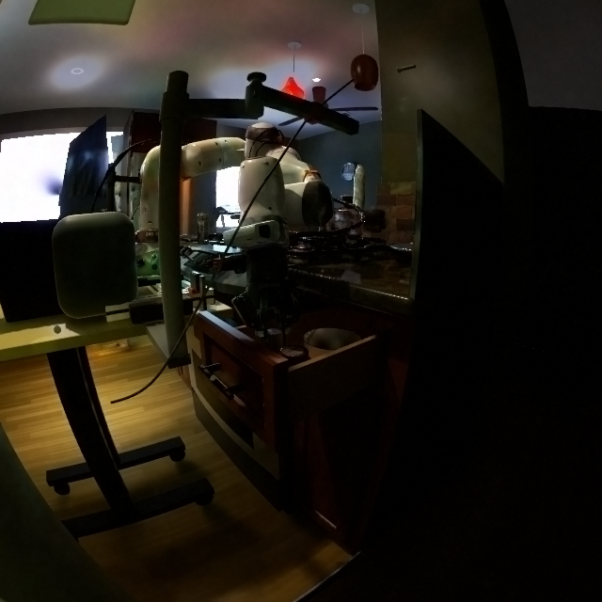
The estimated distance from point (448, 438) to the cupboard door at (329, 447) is 58.0cm.
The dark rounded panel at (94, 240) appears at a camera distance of 49.2cm.
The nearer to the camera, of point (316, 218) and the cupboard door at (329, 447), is point (316, 218).
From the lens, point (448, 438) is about 93.6cm away.
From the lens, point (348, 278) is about 55.1cm away.
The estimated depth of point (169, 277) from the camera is 38.8cm.
